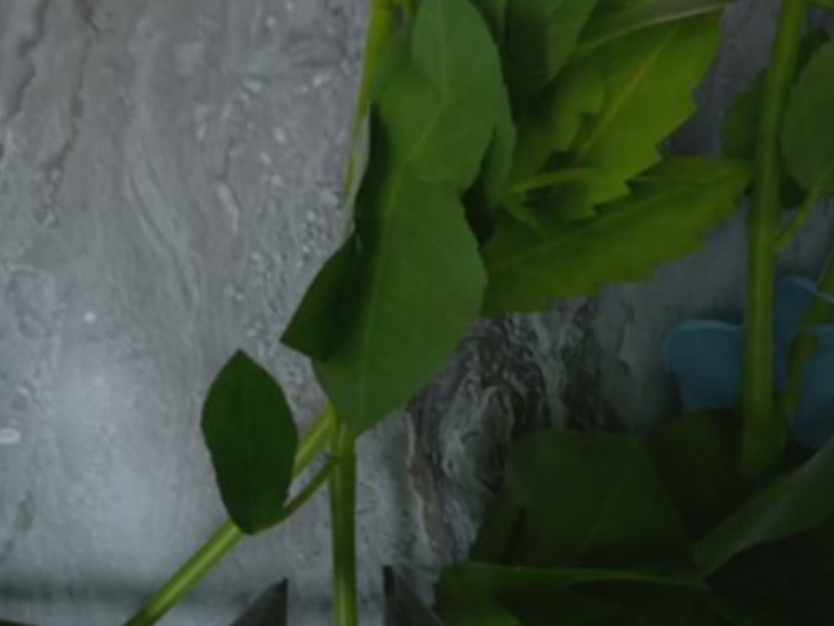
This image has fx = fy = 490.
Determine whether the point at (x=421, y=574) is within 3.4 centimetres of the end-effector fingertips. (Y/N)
N
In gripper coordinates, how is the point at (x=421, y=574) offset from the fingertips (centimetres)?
The hand-frame displacement from the fingertips to the point at (x=421, y=574) is 2.4 centimetres right, 1.7 centimetres down and 3.9 centimetres forward.
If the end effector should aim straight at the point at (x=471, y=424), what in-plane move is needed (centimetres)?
3.8 centimetres right and 2.7 centimetres up in the gripper frame.
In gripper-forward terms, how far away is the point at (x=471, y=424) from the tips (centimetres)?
That'd be 3.8 centimetres.
